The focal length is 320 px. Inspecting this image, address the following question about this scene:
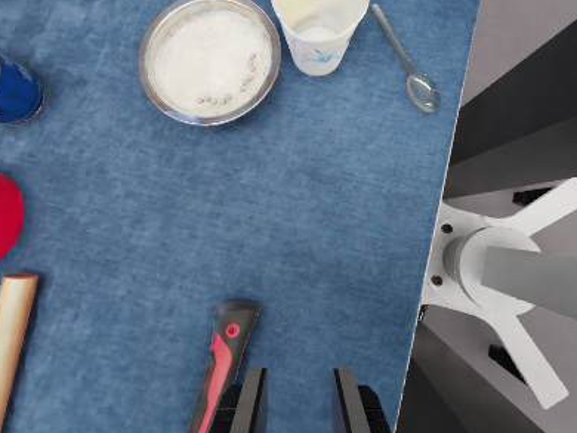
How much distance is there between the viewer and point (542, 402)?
2.608ft

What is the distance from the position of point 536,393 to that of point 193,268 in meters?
0.885

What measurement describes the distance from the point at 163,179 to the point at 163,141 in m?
0.040

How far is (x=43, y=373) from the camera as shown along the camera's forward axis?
0.331 m

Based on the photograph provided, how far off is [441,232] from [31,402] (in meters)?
0.782

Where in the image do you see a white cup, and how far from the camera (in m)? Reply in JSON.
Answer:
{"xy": [330, 11], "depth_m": 0.284}

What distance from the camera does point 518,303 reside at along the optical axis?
0.646 metres

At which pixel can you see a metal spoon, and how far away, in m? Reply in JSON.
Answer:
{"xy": [416, 87], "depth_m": 0.308}

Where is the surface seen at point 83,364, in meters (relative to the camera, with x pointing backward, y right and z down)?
(-0.329, -0.188, 0.131)

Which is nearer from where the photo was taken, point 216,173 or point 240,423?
point 240,423

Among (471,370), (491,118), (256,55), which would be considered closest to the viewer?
(256,55)

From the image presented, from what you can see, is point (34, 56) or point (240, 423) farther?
point (34, 56)

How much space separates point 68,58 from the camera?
0.335m

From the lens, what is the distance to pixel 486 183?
2.235 feet

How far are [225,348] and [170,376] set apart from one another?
0.069 m

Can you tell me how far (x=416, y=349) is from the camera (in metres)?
0.653

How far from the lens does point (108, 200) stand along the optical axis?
0.329 metres

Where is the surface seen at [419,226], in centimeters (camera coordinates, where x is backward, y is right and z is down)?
(-30.8, 12.5, 0.7)

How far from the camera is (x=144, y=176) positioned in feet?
1.074
